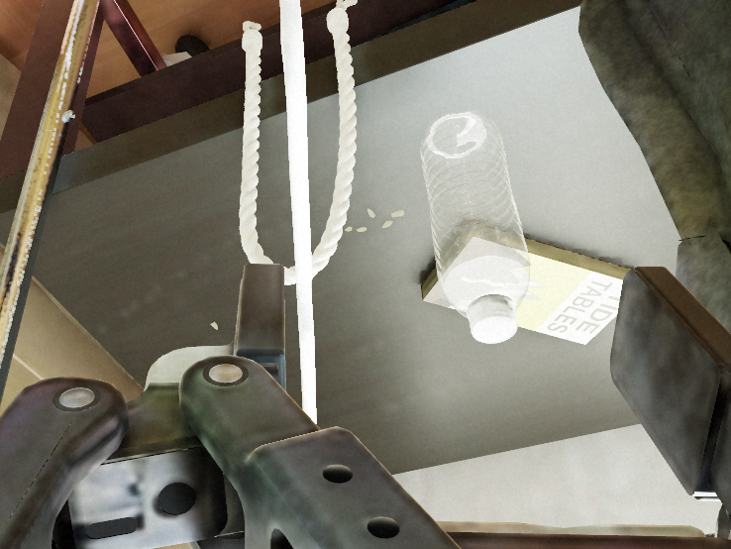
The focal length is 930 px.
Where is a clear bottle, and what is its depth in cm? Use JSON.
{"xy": [479, 187], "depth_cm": 64.9}
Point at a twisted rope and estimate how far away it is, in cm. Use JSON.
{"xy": [344, 167], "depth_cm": 65.7}
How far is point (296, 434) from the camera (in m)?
0.107
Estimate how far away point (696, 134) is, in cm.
48.5
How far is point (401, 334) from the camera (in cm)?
92.3
